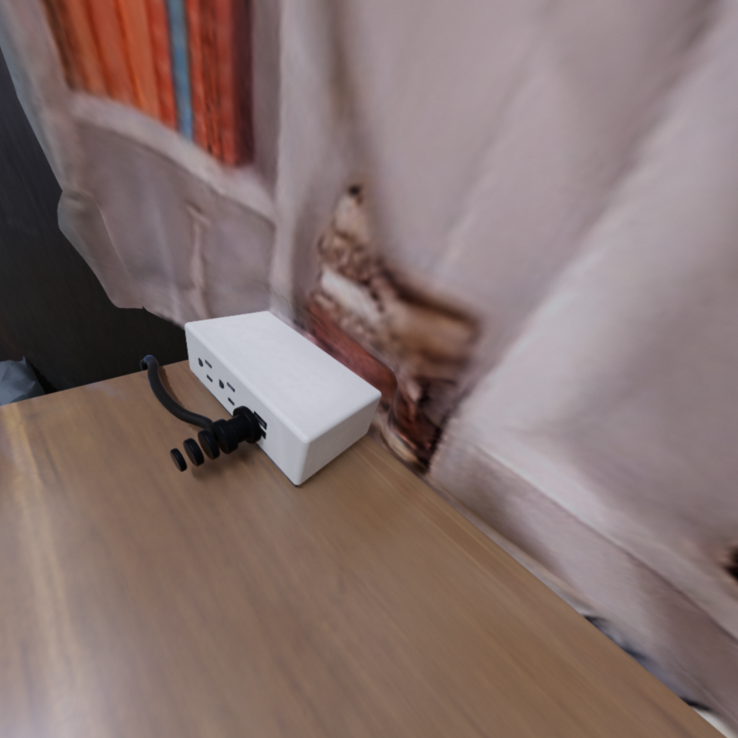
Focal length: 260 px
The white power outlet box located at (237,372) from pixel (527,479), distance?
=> 17.3 cm
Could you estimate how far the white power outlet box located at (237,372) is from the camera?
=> 16.0 cm
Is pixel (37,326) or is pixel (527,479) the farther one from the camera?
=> pixel (37,326)
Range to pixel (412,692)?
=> 10.4 cm
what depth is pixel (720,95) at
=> 7.6 cm
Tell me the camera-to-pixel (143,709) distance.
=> 8.3 cm
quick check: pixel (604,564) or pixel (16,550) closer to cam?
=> pixel (16,550)
